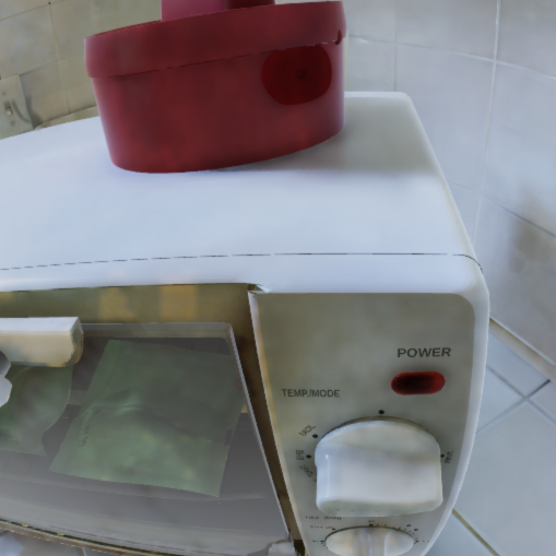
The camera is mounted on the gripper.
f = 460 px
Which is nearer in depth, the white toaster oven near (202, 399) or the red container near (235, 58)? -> The white toaster oven.
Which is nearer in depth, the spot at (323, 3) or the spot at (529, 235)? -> The spot at (323, 3).
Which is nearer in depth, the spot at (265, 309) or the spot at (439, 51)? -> The spot at (265, 309).
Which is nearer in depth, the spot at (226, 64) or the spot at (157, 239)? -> The spot at (157, 239).
